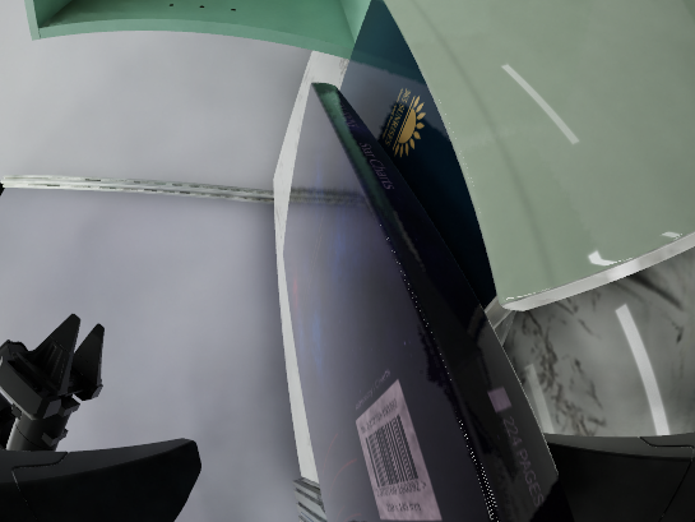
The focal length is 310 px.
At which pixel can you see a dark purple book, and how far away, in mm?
(490, 484), 35 mm

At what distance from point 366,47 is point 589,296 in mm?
206

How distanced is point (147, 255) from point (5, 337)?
1.430 ft

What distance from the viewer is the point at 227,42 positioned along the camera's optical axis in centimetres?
47.2

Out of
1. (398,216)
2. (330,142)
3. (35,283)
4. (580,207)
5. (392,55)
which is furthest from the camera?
(35,283)

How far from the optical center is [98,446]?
0.373 m

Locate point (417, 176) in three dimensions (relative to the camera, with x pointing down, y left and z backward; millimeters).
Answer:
(-37, -31, -131)

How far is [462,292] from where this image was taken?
0.062 m

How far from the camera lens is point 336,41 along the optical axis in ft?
0.732

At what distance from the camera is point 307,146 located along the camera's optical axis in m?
0.163

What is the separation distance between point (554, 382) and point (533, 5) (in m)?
0.125

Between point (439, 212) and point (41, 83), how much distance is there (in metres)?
0.876

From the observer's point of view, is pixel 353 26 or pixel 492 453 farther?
pixel 353 26

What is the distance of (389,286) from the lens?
6.9 centimetres

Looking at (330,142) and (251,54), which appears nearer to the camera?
(330,142)

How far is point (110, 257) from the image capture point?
1.913 ft

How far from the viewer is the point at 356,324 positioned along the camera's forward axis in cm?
8.8

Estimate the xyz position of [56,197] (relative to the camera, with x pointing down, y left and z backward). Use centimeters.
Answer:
(-17.3, 82.7, -57.9)
